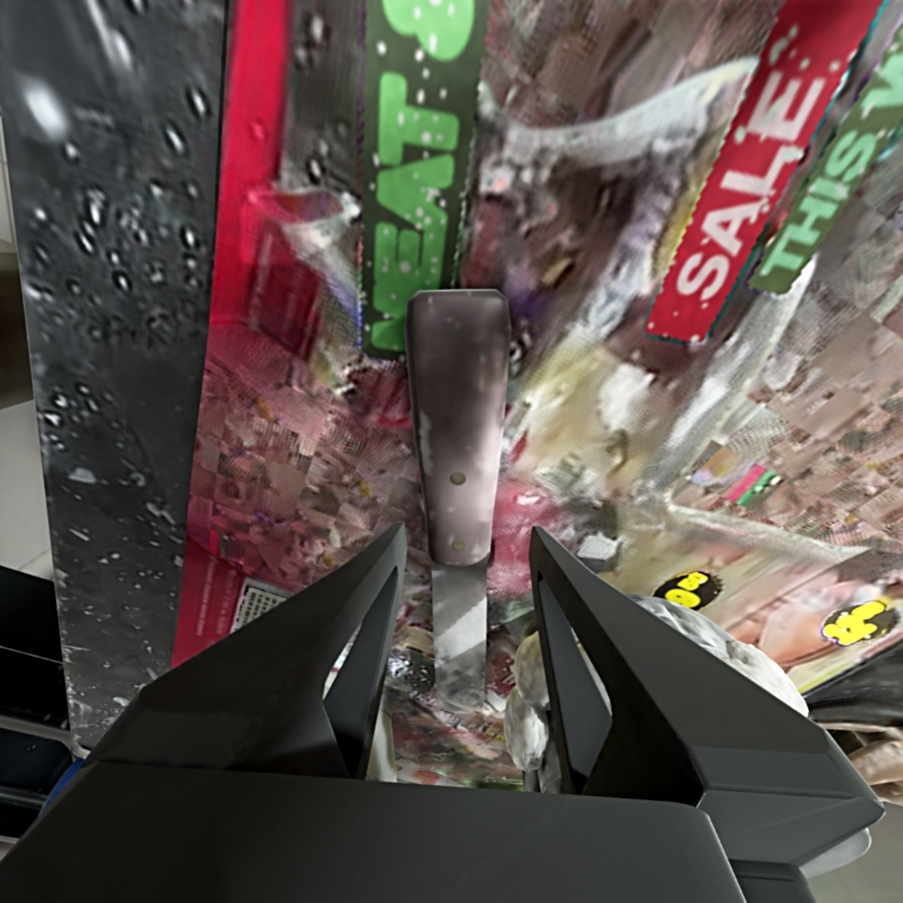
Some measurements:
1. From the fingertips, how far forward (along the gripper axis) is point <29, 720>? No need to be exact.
around 0.02 m
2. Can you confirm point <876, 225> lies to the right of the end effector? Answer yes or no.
yes
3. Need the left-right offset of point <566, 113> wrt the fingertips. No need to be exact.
right by 0.02 m
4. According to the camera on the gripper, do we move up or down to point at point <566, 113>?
up
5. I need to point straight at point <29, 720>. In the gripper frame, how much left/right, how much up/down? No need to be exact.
left by 0.34 m, down by 0.23 m
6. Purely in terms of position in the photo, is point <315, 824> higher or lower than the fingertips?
lower
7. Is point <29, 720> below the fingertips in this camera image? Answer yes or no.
yes
